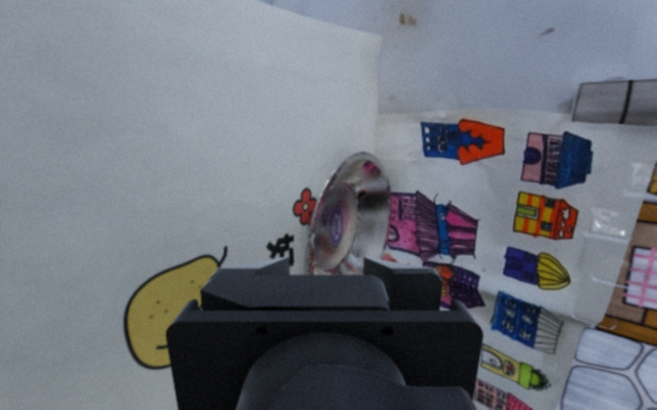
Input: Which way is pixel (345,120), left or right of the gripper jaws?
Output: Right
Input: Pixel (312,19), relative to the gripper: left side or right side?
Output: Left
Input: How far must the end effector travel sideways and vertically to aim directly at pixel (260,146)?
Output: Left: 46 mm and up: 76 mm
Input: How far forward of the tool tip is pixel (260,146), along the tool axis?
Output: About 31 mm
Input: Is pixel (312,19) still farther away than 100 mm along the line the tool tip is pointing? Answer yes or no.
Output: No
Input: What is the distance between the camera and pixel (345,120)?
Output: About 293 mm
